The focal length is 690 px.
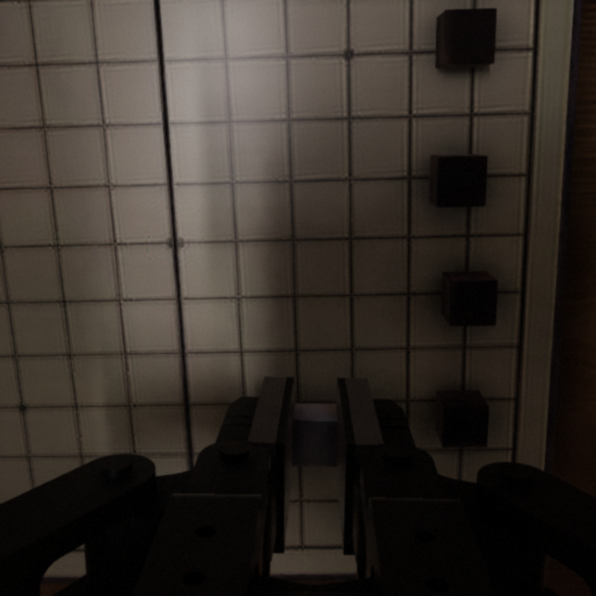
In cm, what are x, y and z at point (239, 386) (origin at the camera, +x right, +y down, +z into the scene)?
(-1.5, 2.3, 17.6)

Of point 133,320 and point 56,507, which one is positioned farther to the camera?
point 133,320

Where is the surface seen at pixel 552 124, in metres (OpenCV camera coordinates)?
(0.059, -0.040, 0.159)

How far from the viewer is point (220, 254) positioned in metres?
0.168

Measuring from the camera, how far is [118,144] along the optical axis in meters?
0.162

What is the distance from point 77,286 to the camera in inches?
6.72

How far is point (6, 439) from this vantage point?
181mm

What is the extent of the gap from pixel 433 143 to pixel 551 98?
28 millimetres

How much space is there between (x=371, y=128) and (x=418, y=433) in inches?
3.06

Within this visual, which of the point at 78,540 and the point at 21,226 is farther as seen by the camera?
the point at 21,226

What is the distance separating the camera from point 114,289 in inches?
6.71

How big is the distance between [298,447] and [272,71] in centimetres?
8.5

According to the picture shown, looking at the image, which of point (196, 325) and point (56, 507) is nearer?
point (56, 507)

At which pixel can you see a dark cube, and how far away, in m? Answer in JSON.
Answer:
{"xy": [471, 27], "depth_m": 0.144}

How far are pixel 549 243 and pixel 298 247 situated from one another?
0.060m

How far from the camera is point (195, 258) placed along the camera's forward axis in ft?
0.552

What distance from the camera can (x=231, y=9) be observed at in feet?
0.506

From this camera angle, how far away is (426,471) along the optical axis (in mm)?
110
